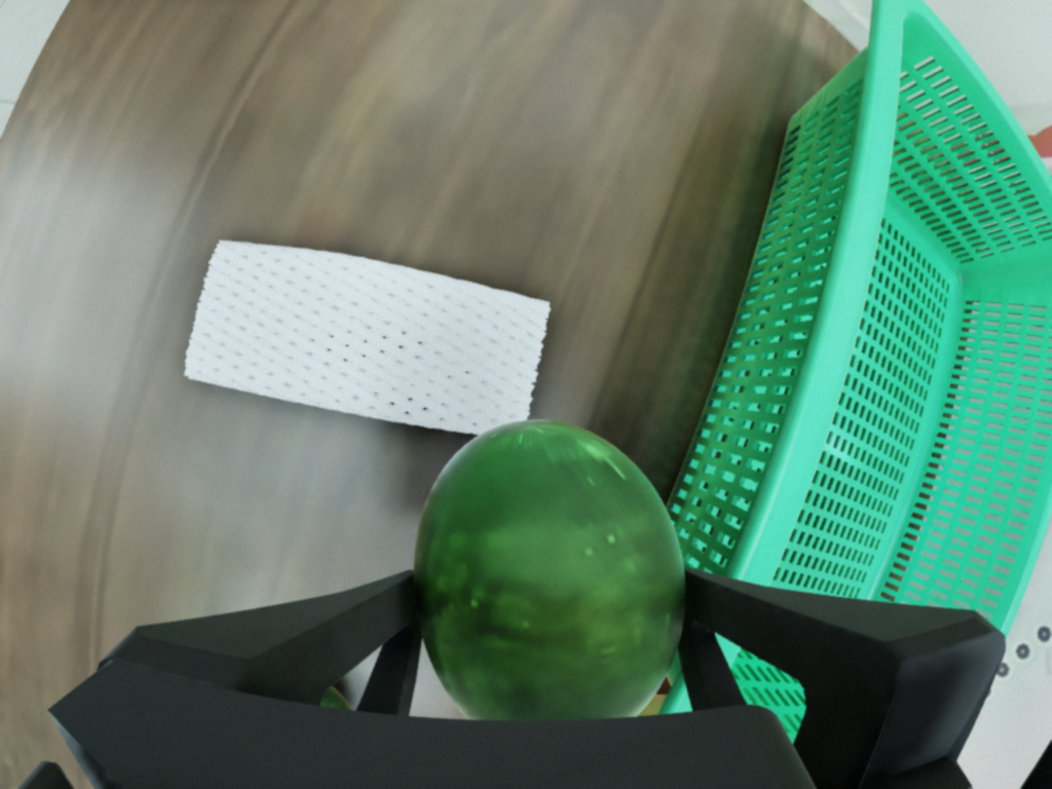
Operator: Width of the white foam net located at (x=295, y=288) greater than 10 cm?
Robot: No.
Operator: Along the viewing direction, how far away is the green basket located at (x=797, y=451), in cm?
Robot: Looks like 14.4 cm.
